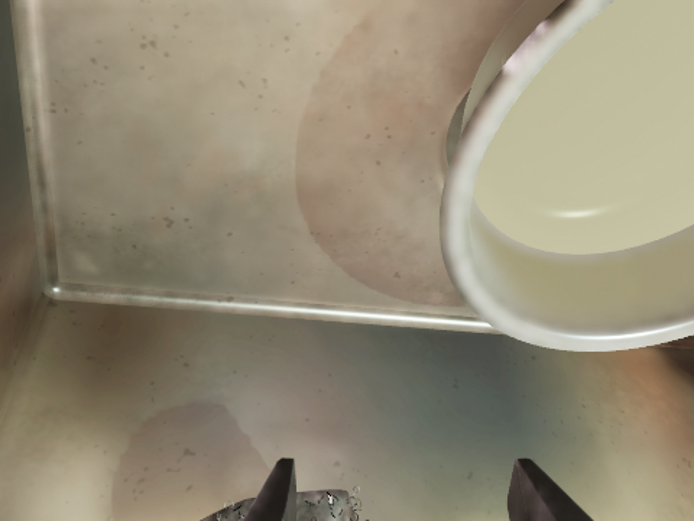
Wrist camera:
From where this photo was taken, how far away is pixel <55, 201>? Round it. 0.35 m
From the camera's point of view, which is nearer: pixel <226, 333> or pixel <93, 511>? Pixel <93, 511>
Report the depth value at pixel <223, 201>. Round it. 0.37 m
How far away from the viewer does pixel <155, 452> sit? Round it. 0.34 m
